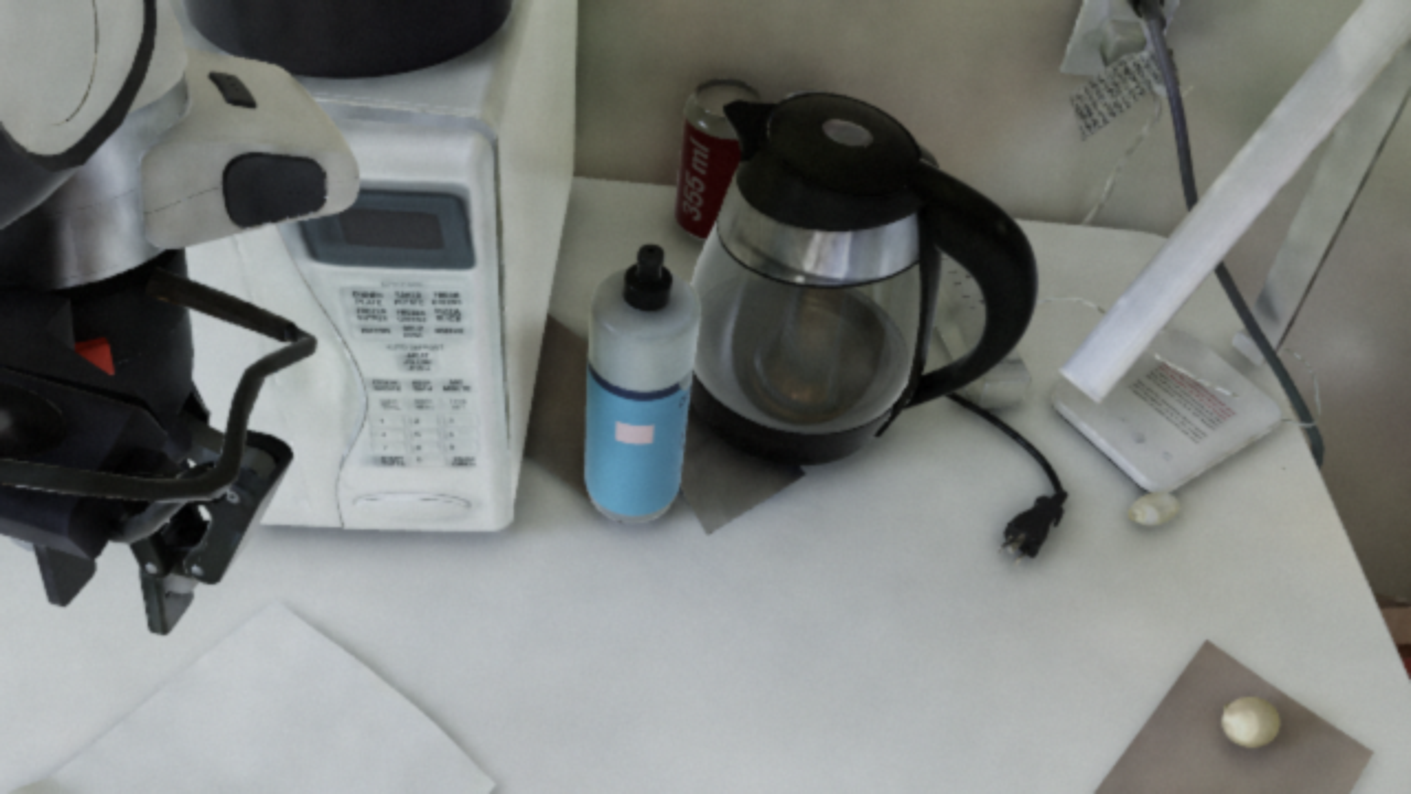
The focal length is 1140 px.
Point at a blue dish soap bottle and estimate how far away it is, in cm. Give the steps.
Location: (627, 382)
Edges: (586, 390), (689, 401)
Span in pixels = sqrt((689 - 586)^2 + (401 - 390)^2) = 104 px
True span ≈ 6.1 cm
Distance from the camera = focal length * true span / span in pixels = 1140 * 6.1 / 104 = 66.9 cm
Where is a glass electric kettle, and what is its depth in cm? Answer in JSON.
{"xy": [830, 181], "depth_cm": 66.0}
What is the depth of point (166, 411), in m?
0.371
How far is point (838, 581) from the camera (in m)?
0.740
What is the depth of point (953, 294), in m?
0.892
